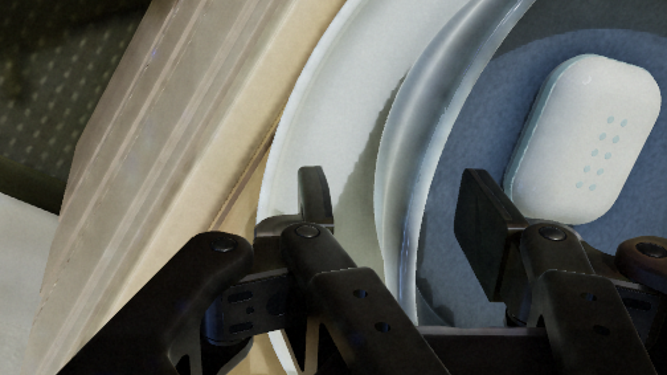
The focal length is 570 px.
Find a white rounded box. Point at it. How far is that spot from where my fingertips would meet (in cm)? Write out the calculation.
Where the fingertips would meet: pixel (388, 194), depth ~ 17.1 cm
White rounded box: pixel (560, 167), depth ~ 19.6 cm
Ahead = object depth - fingertip depth = 19.6 - 17.1 = 2.5 cm
Right of the fingertips ~ 6.4 cm
Down from the fingertips ~ -0.9 cm
Distance = sqrt(ahead**2 + right**2 + down**2) = sqrt(2.5**2 + 6.4**2 + (-0.9)**2) = 6.9 cm
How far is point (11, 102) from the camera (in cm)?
86.4
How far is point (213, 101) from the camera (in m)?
0.260
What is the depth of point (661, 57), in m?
0.205
